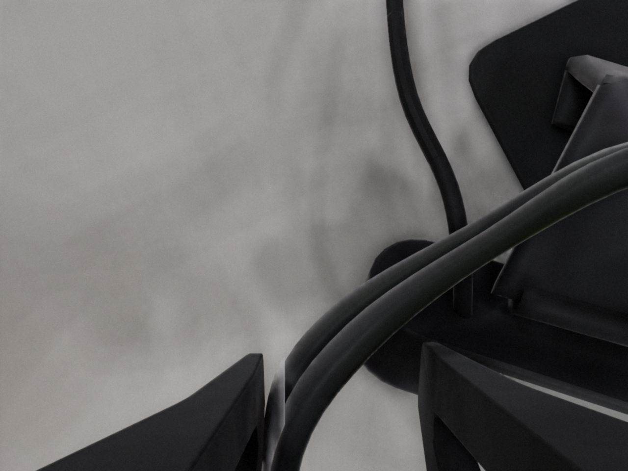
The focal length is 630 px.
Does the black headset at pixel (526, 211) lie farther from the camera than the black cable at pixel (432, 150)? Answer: No
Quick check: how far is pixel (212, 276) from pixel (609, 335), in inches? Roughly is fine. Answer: roughly 4 in
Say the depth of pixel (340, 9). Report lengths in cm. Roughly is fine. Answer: It's about 17 cm away.
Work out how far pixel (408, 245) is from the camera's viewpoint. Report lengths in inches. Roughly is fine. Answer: 6 in, roughly.
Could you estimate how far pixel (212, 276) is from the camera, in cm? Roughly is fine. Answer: That's 15 cm.
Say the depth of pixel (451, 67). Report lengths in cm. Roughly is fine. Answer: Its depth is about 17 cm.
